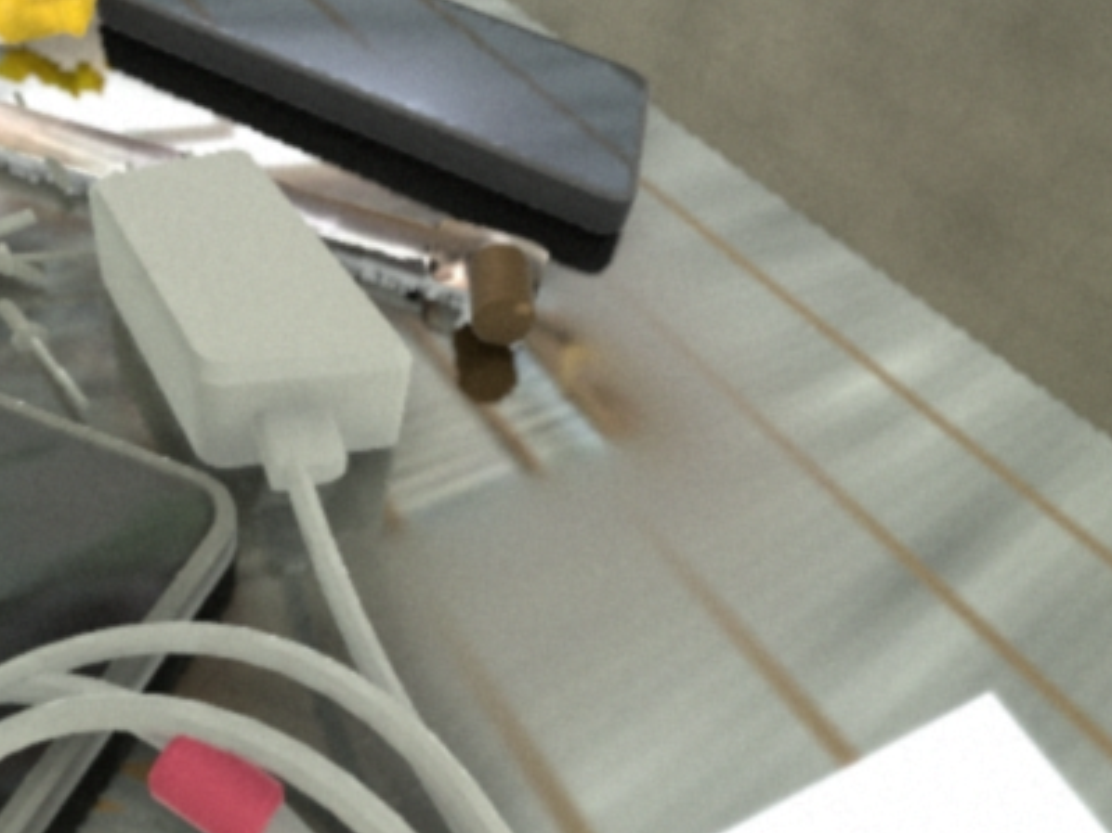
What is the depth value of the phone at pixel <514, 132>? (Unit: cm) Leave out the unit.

22.0

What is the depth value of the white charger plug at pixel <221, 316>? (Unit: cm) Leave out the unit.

12.8

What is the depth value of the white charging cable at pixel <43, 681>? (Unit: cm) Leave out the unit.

9.2

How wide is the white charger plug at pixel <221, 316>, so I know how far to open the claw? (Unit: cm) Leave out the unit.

3.7

